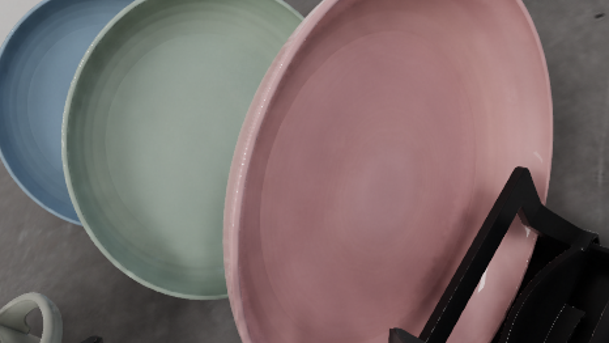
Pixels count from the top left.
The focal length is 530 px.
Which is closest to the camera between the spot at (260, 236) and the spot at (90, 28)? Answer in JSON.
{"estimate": "spot at (260, 236)"}

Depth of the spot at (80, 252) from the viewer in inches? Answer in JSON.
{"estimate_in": 20.0}

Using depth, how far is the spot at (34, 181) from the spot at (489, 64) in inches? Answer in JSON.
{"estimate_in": 13.1}

